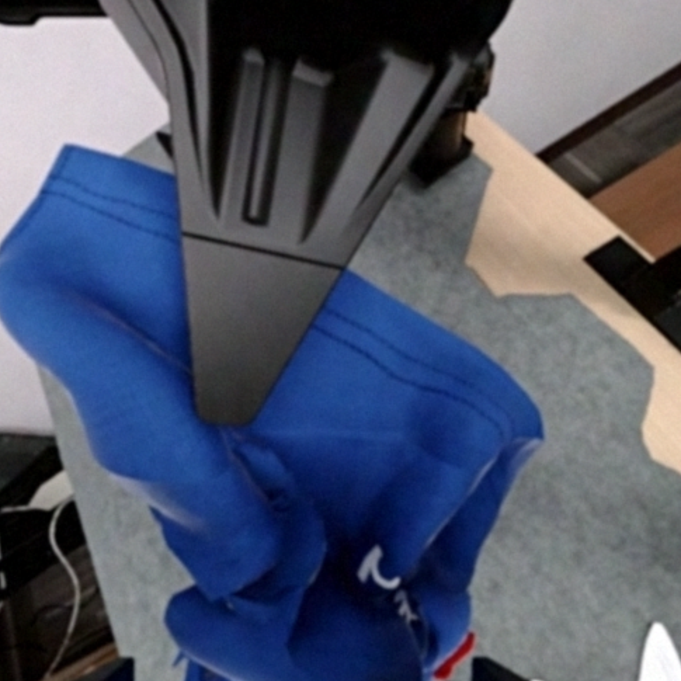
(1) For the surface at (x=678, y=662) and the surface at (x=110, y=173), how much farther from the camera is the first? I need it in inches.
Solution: ~6.2 in
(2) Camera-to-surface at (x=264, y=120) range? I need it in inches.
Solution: ~2.5 in
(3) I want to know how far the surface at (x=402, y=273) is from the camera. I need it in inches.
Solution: ~15.7 in
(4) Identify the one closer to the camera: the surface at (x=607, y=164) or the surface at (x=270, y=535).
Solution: The surface at (x=270, y=535)
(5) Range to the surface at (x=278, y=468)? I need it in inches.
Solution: ~3.5 in
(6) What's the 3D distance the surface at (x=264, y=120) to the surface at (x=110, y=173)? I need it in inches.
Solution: ~2.2 in
